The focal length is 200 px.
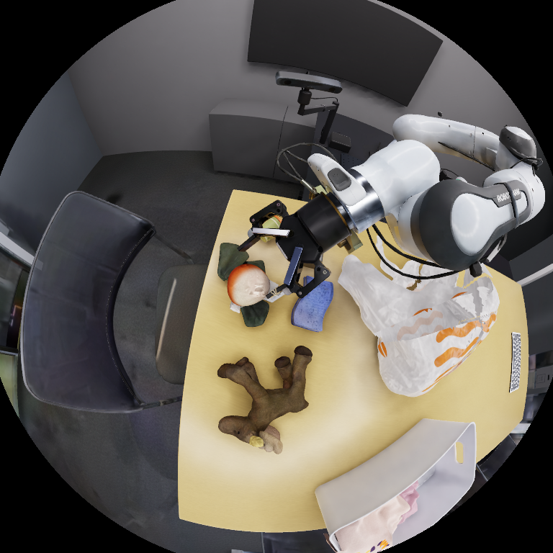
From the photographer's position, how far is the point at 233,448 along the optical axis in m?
0.30

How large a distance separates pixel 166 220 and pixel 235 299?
1607 mm

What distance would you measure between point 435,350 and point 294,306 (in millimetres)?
301

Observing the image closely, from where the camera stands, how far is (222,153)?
1.56 meters

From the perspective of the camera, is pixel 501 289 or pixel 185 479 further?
pixel 501 289

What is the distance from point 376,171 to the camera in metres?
0.22

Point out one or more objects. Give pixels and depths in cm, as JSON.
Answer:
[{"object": "chair", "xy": [52, 320], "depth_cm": 23.2}, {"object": "round plush toy", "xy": [255, 279], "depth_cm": 34.0}, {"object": "white plastic bag", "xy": [394, 309], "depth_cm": 30.4}, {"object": "white plastic bin", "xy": [436, 440], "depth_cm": 23.8}, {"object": "brown plush moose", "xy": [263, 432], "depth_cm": 25.7}]

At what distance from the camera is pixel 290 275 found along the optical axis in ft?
0.95

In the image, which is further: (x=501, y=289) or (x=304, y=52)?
(x=304, y=52)

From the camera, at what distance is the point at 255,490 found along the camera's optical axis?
26.5cm

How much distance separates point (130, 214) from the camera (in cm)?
43.6

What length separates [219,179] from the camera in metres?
1.80

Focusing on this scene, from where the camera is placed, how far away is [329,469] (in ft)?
0.98

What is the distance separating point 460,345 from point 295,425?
0.37 meters

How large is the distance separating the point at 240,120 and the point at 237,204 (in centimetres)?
127.2

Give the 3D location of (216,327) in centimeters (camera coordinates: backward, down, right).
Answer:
(-39.4, 10.5, -12.3)

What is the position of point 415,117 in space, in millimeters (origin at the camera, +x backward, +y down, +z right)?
(-336, -432, 379)

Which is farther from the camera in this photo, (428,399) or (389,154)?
(428,399)
